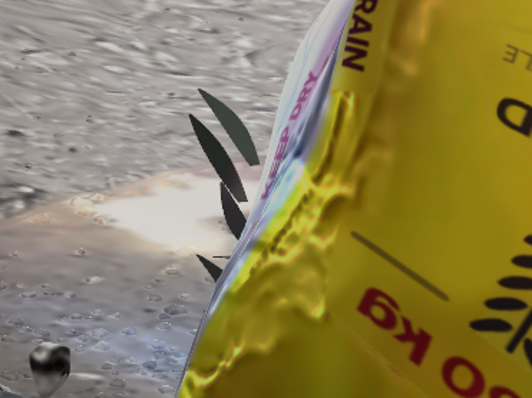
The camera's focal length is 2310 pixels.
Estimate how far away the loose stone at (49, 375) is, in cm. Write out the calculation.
True size ~ 5.3 cm
Edge pixels: (49, 342), (49, 394)
Apparent size = 394 - 342 = 52 px
Depth = focal length * true size / apparent size = 2310 * 5.3 / 52 = 235.4 cm
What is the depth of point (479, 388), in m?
1.57
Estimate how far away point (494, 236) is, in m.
1.54
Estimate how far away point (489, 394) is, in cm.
157.2
